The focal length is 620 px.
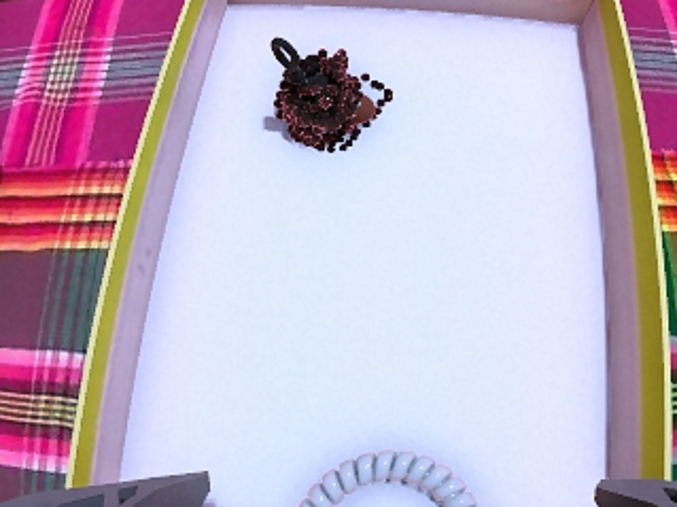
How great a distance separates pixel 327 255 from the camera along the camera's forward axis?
0.20m

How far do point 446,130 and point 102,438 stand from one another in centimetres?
15.1

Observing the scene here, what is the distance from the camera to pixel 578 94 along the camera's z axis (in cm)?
21.4

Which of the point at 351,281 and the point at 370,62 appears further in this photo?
the point at 370,62

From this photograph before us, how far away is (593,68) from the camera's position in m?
0.21

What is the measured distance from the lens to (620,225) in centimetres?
18.2

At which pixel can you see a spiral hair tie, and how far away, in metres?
(453, 486), 0.159 metres

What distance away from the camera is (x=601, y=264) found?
189mm

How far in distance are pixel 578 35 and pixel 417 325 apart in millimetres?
137

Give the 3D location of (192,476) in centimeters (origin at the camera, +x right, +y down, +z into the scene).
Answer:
(-3.0, 4.5, 11.7)

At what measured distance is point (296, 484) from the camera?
0.17 metres

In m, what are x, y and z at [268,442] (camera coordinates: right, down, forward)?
(-0.021, 0.056, 0.176)

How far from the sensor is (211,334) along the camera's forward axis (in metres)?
0.19

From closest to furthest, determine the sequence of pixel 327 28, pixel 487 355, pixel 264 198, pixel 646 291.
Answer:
pixel 646 291 < pixel 487 355 < pixel 264 198 < pixel 327 28

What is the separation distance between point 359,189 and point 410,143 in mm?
25

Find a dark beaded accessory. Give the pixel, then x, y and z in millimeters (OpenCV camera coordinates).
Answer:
[306,92], at (-11, -53, 198)

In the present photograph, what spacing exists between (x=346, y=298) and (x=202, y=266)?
48mm

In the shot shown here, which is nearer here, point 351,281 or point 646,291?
point 646,291

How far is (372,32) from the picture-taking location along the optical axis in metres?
0.23
